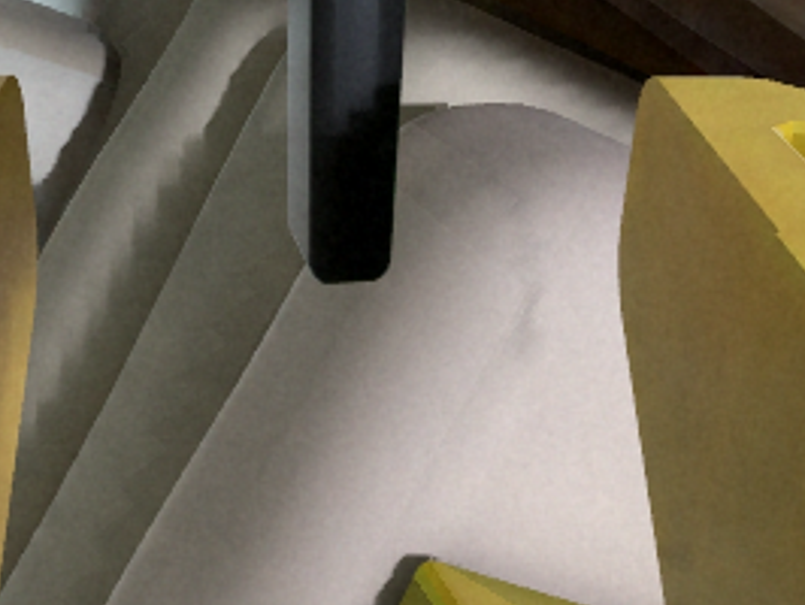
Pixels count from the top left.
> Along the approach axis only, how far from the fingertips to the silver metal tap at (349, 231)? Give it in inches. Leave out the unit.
0.6
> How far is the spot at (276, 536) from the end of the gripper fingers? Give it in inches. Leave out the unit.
11.5
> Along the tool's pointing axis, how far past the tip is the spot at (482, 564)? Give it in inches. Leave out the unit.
5.7
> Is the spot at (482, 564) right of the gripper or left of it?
right
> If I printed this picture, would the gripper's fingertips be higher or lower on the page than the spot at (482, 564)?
higher
